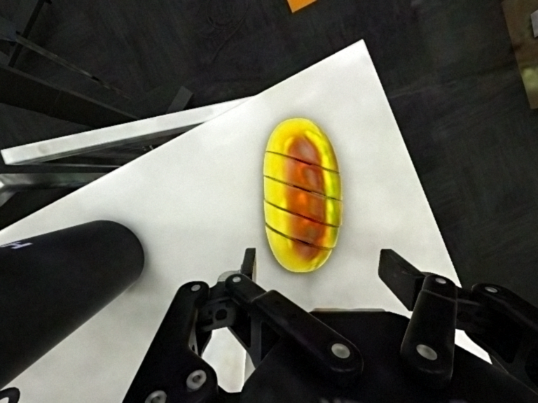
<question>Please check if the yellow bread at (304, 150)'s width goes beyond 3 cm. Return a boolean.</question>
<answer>true</answer>
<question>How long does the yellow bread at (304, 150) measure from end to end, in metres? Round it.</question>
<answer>Probably 0.15 m.</answer>
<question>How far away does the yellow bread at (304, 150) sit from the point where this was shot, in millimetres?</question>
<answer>Depth: 194 mm.</answer>
